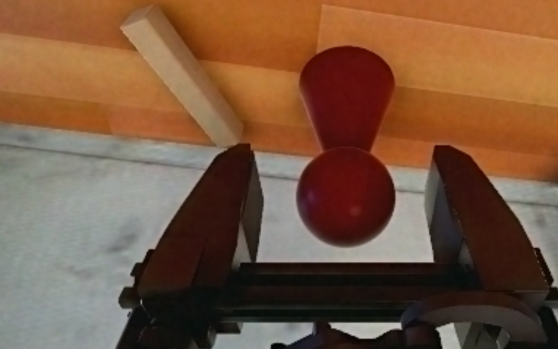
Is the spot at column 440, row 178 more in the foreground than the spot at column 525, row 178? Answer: Yes
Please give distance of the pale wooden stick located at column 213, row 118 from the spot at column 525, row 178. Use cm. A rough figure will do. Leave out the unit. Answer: 16
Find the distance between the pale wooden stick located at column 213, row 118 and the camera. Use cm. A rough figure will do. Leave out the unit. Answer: 17
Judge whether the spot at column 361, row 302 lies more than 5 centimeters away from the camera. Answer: Yes
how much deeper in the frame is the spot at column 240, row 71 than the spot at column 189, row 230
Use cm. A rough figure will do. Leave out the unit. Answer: 6
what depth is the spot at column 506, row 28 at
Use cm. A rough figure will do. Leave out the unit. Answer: 13
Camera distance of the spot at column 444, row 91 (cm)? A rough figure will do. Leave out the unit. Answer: 15
